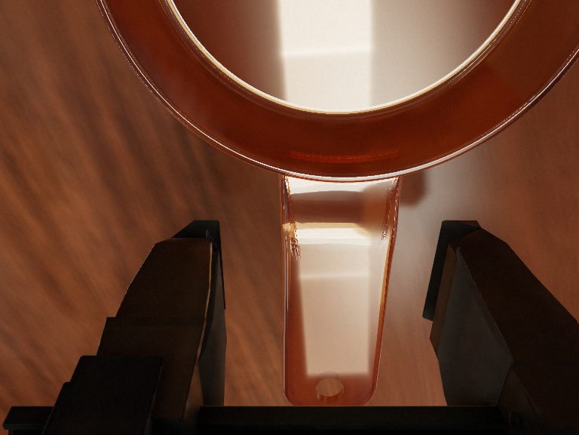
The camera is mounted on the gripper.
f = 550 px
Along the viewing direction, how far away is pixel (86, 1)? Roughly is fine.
The estimated depth of pixel (86, 1) from the camera is 11 centimetres.
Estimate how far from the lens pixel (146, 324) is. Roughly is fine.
From where the picture was taken, pixel (146, 324) is about 8 centimetres away.
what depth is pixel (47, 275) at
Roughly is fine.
The distance between the lens and pixel (47, 275) is 15 centimetres.
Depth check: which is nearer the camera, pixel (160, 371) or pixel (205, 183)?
Of pixel (160, 371) and pixel (205, 183), the camera is closer to pixel (160, 371).
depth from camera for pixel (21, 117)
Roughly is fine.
The camera sees pixel (21, 117) at a depth of 12 centimetres.
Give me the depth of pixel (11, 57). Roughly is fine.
In this image, the depth of pixel (11, 57) is roughly 11 centimetres.
